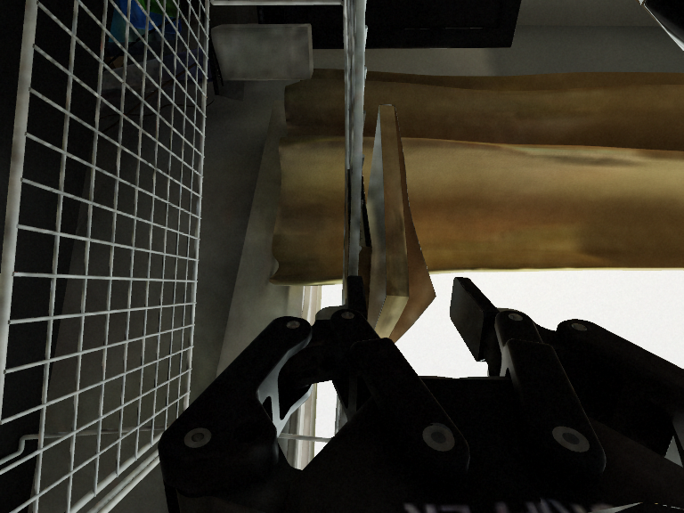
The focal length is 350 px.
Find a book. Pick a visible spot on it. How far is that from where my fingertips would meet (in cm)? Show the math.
Where the fingertips would meet: at (405, 295), depth: about 16.9 cm
Book: at (403, 254), depth: about 17.2 cm
Ahead = object depth - fingertip depth = 17.2 - 16.9 = 0.3 cm
Right of the fingertips: about 0.0 cm
Down from the fingertips: about -2.0 cm
Distance = sqrt(ahead^2 + right^2 + down^2) = sqrt(0.3^2 + 0.0^2 + (-2.0)^2) = 2.0 cm
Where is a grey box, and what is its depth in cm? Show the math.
Position in the image: (231, 41)
Opposite edges: (215, 52), (312, 52)
Span in the image = 312 - 215 = 97 px
Physical span: about 20.7 cm
Distance = focal length * physical span / span in the image = 350 * 20.7 / 97 = 74.7 cm
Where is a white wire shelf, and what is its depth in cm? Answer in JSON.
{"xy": [23, 72], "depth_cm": 20.2}
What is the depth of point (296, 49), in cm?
74.4
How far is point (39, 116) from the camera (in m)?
0.43
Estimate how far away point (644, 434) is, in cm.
9.8
